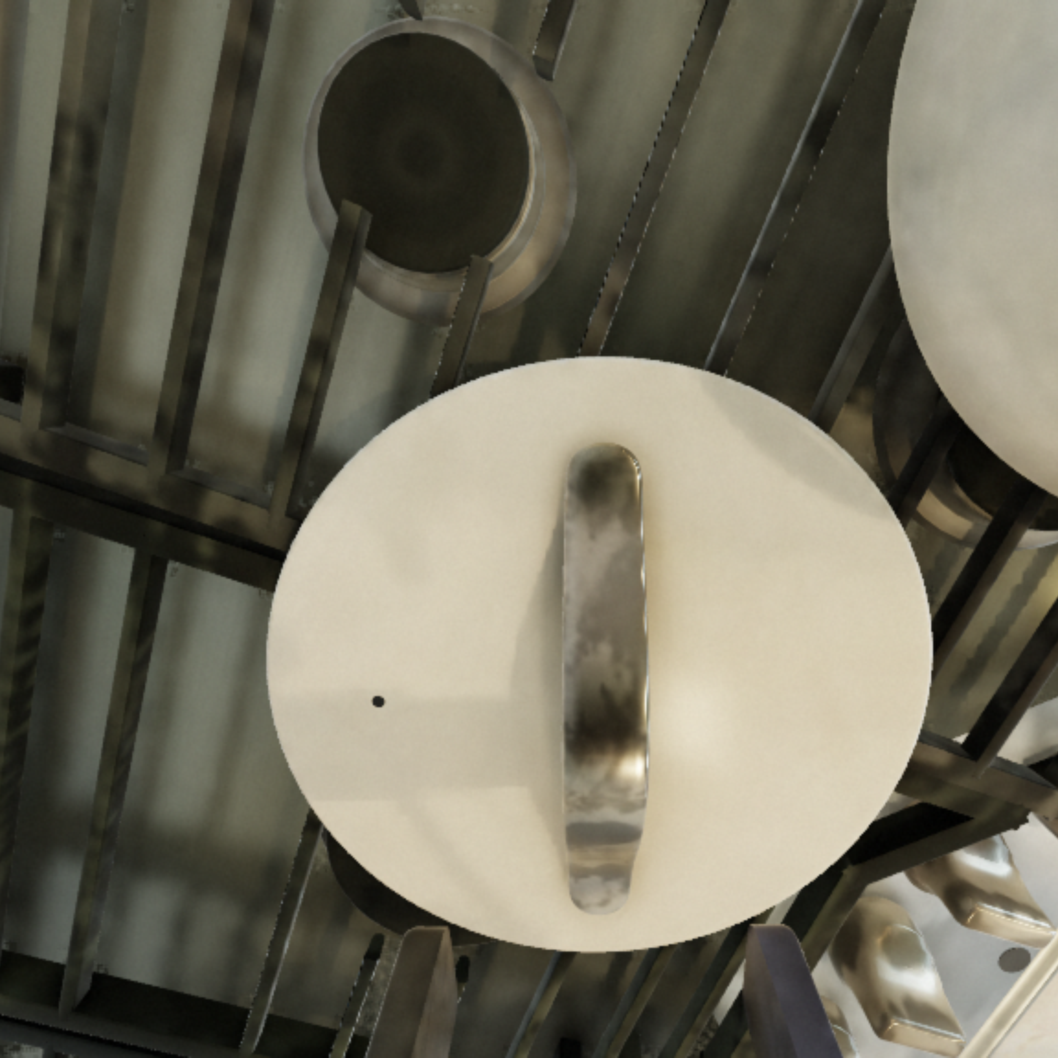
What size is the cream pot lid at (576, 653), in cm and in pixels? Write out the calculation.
Actual span ≈ 19.9 cm
Endpoints: (266, 653), (932, 653)
Span in the image = 932 − 266 = 666 px
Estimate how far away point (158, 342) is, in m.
0.19
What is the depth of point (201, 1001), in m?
0.23
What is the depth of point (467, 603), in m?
0.16
